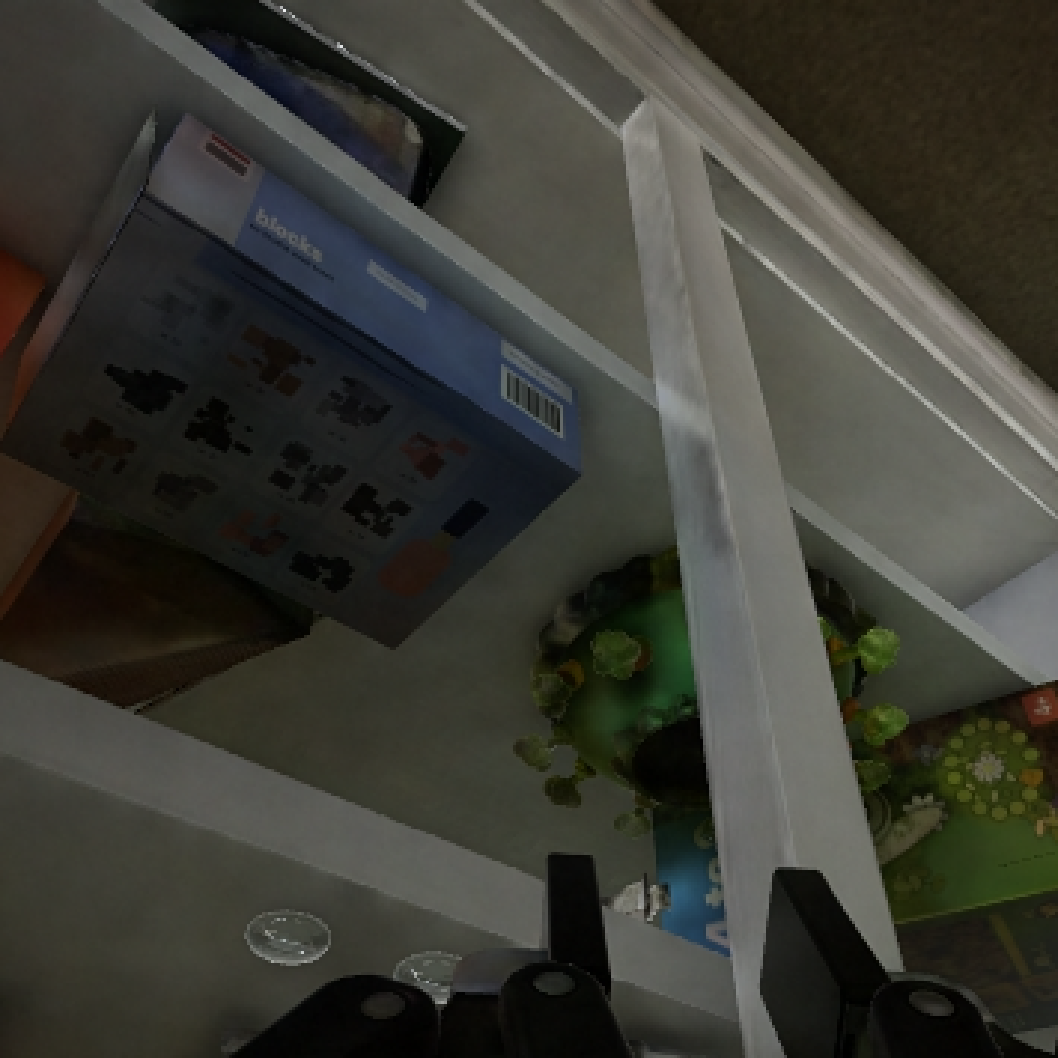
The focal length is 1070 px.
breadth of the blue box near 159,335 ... 7.9 inches.
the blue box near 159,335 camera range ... 15.2 inches.
